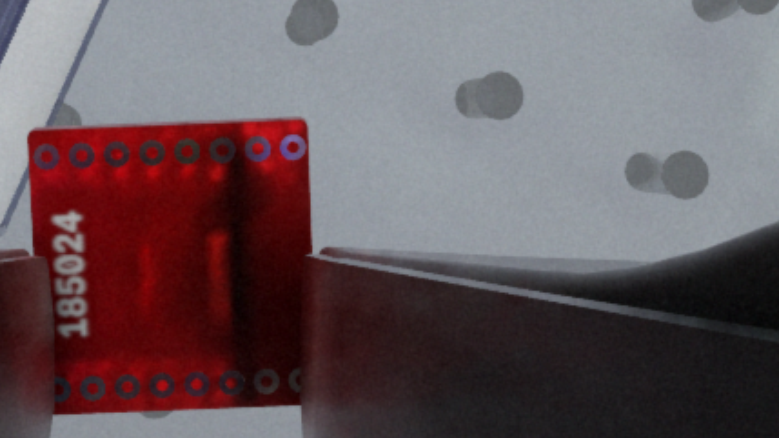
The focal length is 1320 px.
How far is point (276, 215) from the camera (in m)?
0.093
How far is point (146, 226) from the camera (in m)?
0.093
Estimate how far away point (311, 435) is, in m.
0.081
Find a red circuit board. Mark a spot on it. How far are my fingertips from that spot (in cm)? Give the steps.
Where the fingertips would meet: at (164, 307), depth ~ 9.3 cm
Red circuit board: at (200, 220), depth ~ 9.3 cm
Forward = object depth - fingertip depth = 9.3 - 9.3 = 0.0 cm
Right of the fingertips ~ 0.3 cm
Down from the fingertips ~ -0.6 cm
Distance = sqrt(forward**2 + right**2 + down**2) = sqrt(0.0**2 + 0.3**2 + (-0.6)**2) = 0.7 cm
